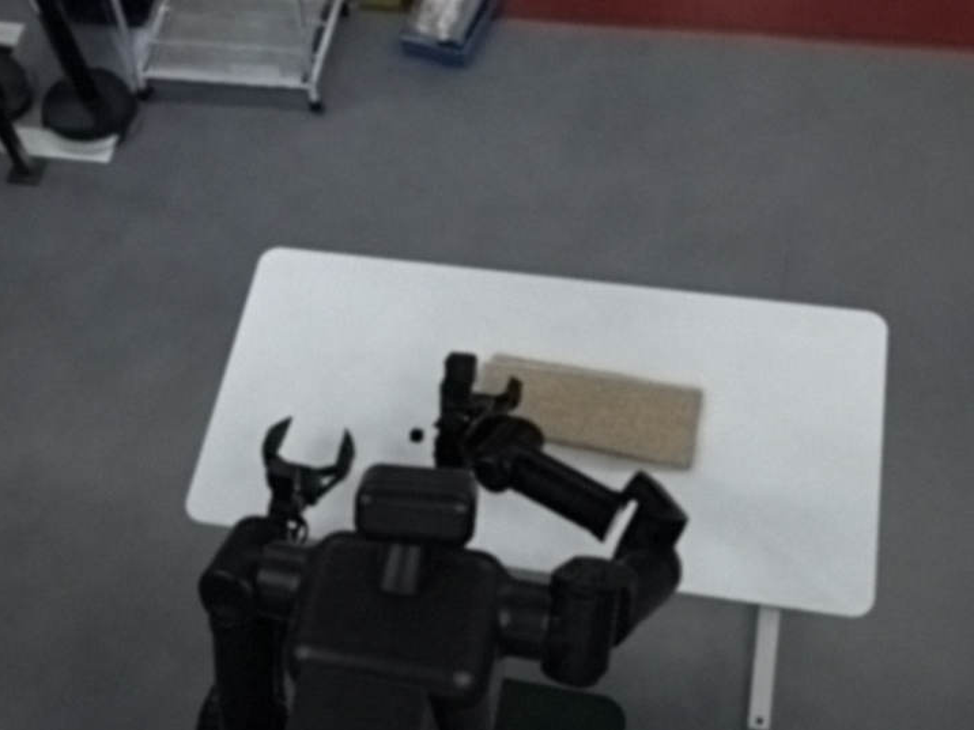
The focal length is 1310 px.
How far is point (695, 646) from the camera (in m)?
2.957
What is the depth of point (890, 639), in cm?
292.3
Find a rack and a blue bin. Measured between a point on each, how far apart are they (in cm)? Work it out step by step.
Rack: pixel (253, 60), depth ≈ 382.1 cm
Blue bin: pixel (461, 6), depth ≈ 380.0 cm
Offset across the image ≈ 62.4 cm
Depth offset = 382.1 − 380.0 = 2.1 cm
Straight-line distance = √(offset across the image² + depth offset²) = √(62.4² + 2.1²) = 62.4 cm
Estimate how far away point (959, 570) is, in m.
2.983
